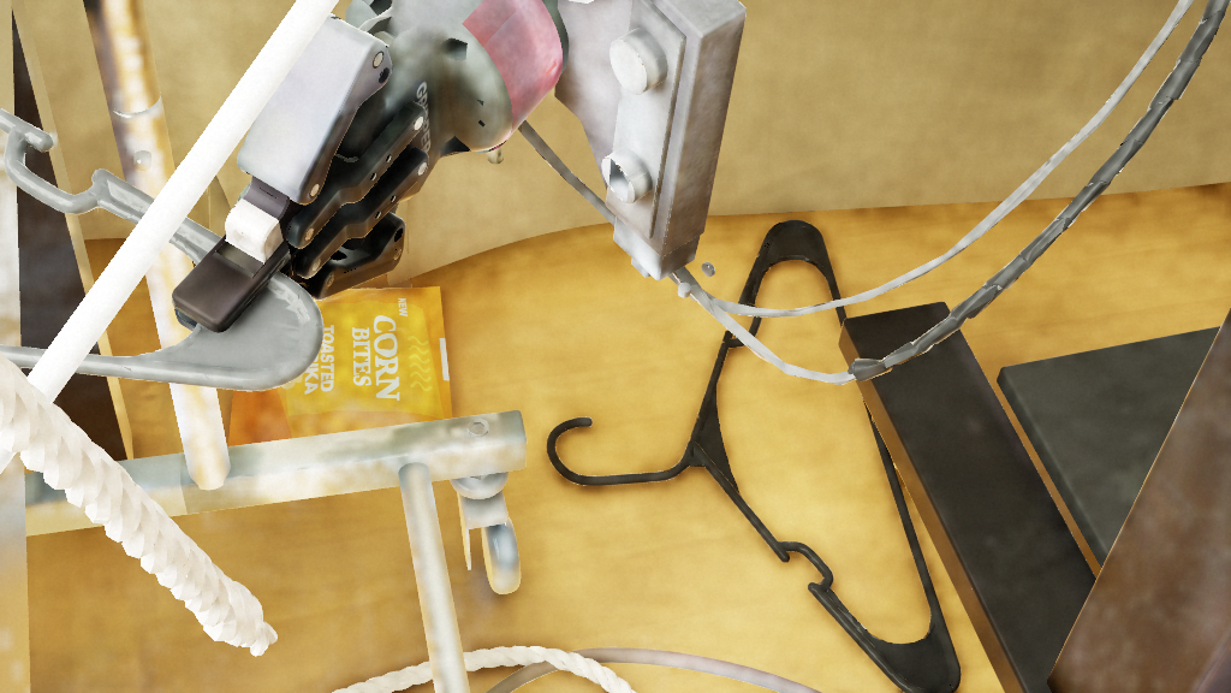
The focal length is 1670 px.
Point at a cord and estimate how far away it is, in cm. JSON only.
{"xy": [216, 602], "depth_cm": 40.1}
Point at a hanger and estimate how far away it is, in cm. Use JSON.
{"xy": [929, 659], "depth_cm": 103.0}
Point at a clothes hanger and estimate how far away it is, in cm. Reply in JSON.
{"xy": [231, 362], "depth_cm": 54.3}
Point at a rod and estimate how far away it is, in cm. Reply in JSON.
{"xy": [178, 195], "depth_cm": 33.2}
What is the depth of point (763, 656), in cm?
103.1
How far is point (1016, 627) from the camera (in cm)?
91.8
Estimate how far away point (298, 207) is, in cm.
55.7
